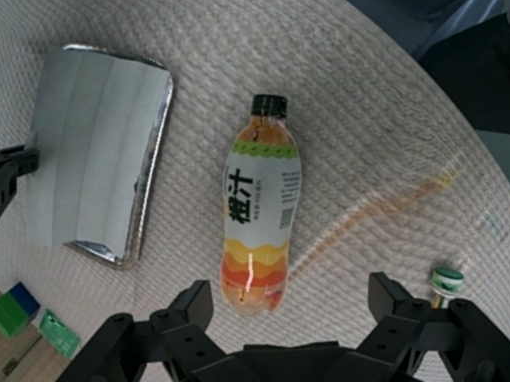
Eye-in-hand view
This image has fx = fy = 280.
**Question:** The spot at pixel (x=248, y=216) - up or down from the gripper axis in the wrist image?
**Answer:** Up

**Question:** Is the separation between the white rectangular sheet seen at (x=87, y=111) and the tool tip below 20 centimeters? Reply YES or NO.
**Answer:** NO

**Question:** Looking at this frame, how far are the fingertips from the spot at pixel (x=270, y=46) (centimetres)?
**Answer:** 22.4 centimeters

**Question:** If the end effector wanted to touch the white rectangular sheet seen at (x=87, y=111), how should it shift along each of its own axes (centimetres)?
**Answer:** Left by 19.9 centimeters / up by 13.1 centimeters / forward by 8.8 centimeters

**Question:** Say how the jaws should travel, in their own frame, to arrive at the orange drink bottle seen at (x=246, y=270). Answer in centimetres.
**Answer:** Left by 3.7 centimeters / down by 2.3 centimeters / forward by 8.9 centimeters

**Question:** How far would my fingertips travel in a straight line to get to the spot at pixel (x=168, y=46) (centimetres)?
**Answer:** 26.4 centimeters

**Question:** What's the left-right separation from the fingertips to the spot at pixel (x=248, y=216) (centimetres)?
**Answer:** Left by 3.2 centimeters

